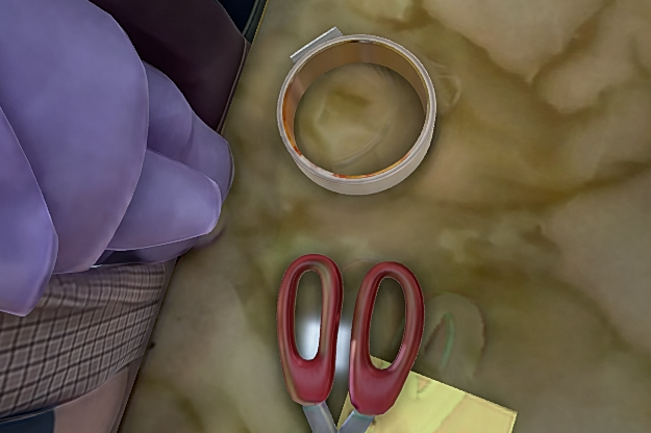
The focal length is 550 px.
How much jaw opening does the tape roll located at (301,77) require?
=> 8.7cm
